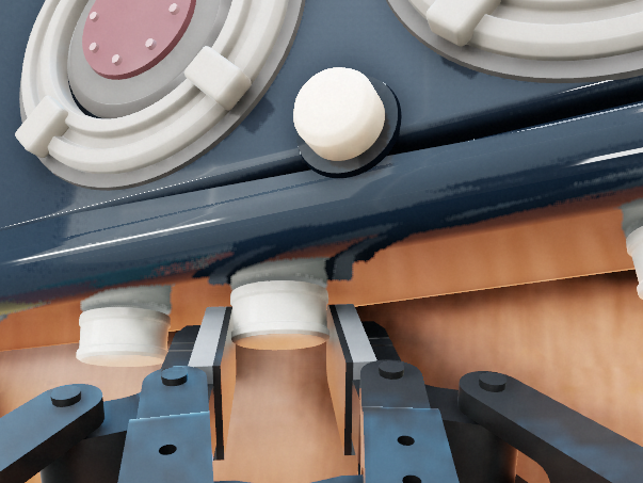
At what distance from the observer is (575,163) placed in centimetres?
10.5

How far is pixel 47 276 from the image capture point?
15.1 cm

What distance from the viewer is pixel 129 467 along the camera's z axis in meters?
0.078

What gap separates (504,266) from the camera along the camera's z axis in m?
0.140

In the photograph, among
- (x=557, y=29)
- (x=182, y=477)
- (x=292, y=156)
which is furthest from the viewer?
(x=292, y=156)

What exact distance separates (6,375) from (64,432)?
0.505 feet

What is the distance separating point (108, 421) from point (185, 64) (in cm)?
8.6

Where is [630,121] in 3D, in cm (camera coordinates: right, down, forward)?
(5.4, -2.1, 10.3)

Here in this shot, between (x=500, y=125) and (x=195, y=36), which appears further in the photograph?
(x=195, y=36)

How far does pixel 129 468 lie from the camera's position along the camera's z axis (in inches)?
3.05

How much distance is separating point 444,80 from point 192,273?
7.1 centimetres

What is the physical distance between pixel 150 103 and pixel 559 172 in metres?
0.098

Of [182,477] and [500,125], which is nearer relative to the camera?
[182,477]

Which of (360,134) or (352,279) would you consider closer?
(360,134)

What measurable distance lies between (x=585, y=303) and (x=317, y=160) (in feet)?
0.267

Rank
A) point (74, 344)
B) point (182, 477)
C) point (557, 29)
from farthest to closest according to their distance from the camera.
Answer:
point (74, 344), point (557, 29), point (182, 477)

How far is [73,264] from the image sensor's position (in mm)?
147

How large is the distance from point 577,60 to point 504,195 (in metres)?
0.028

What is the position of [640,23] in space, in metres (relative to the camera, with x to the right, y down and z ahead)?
(0.055, -0.037, 0.102)

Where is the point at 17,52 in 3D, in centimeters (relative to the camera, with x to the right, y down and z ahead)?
(-9.5, -5.9, 18.3)

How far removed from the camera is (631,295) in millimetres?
148

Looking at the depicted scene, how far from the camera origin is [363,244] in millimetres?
124

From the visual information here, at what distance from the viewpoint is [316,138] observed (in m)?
0.116
